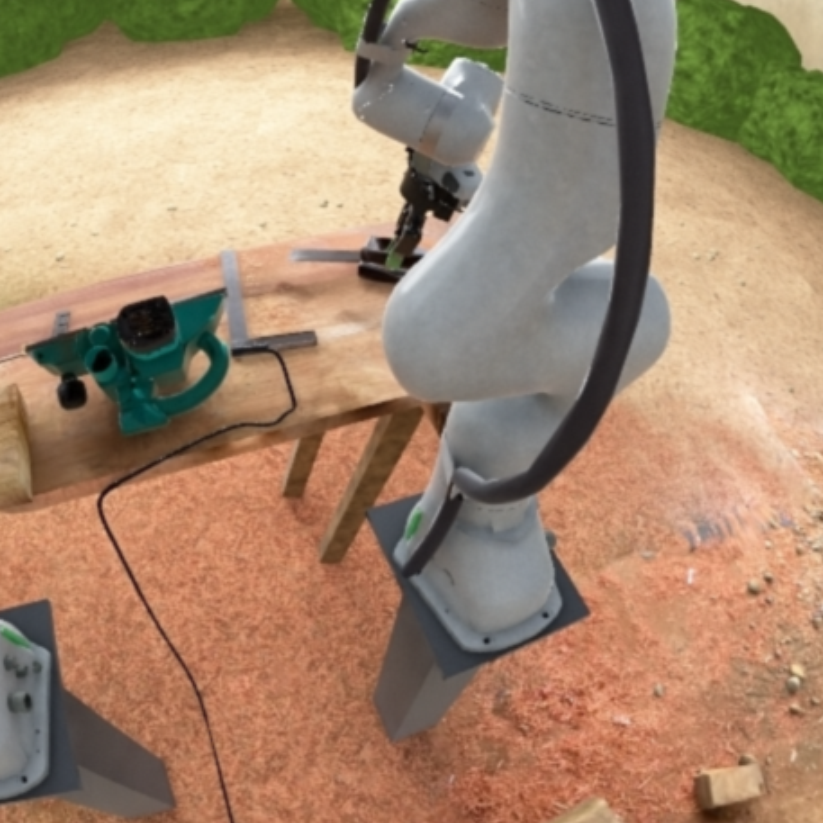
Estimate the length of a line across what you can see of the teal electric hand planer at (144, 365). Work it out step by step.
True size ≈ 17.0 cm
Edge pixels: (122, 309), (168, 424)
Size in pixels = sqrt((168 - 122)^2 + (424 - 309)^2) = 124 px
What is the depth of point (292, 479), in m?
1.598
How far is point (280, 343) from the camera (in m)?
0.947
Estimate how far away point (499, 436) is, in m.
0.525
